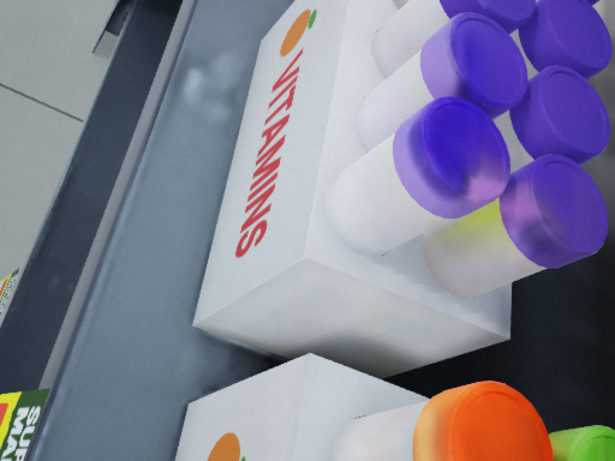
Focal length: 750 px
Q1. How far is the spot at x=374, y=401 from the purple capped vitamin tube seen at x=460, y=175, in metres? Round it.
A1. Around 0.07 meters

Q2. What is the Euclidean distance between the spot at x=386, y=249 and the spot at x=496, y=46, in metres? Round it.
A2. Around 0.07 meters

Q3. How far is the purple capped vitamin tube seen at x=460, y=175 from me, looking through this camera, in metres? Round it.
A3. Around 0.20 meters

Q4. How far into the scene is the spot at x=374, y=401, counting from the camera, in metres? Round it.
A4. Around 0.22 meters

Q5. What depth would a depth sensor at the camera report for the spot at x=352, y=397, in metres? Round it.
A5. Around 0.22 meters

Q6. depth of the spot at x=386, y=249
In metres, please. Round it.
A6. Around 0.24 meters

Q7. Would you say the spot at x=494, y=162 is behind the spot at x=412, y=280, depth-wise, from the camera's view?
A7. No

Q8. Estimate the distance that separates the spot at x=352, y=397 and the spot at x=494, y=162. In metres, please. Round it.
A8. Around 0.08 meters

